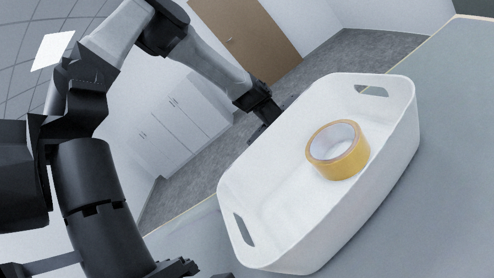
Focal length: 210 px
Question: How much distance separates the camera from the yellow tape at (345, 163)?
[1] 16.6 centimetres
[2] 10.2 centimetres
[3] 6.3 centimetres
[4] 27.0 centimetres
Answer: 4

Question: will need to grip the yellow tape at (345, 163), how wide is it
[1] 26.9 centimetres
[2] 8.8 centimetres
[3] 15.3 centimetres
Answer: 2

